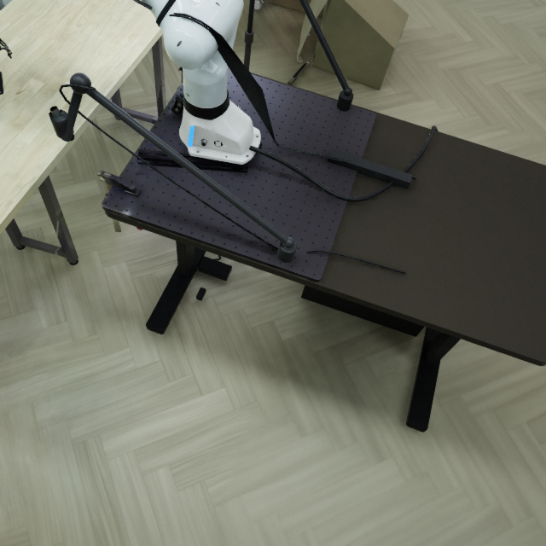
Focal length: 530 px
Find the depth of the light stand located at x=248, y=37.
~193 cm
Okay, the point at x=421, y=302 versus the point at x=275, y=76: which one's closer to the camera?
the point at x=421, y=302
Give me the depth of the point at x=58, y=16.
~185 cm
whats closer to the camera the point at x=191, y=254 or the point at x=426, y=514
the point at x=426, y=514
